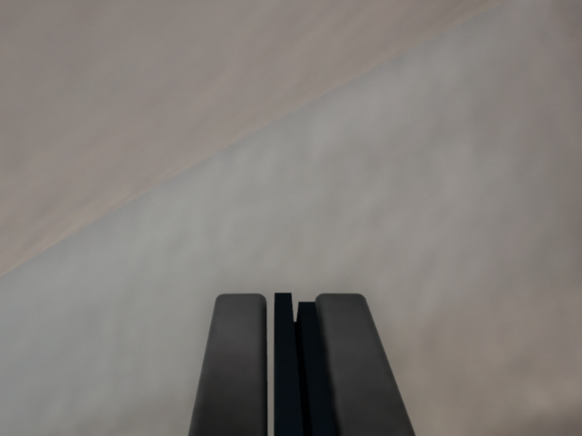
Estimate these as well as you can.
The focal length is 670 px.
Give the range difference of pixel x=345, y=145 relative to pixel x=325, y=67.
=> Something like 0.029 meters.
How far away from the viewer does pixel x=319, y=334 sit?
=> Its depth is about 0.073 meters.
How far does pixel x=222, y=128 lie from the point of view of this shot?
=> About 0.068 meters from the camera.
distance camera pixel x=322, y=329
=> I'd estimate 0.073 meters.
Estimate depth: pixel x=574, y=20.
=> Its depth is about 0.098 meters.
How far away does pixel x=528, y=216 sit from the point where this was shot?
=> It's about 0.093 meters away.
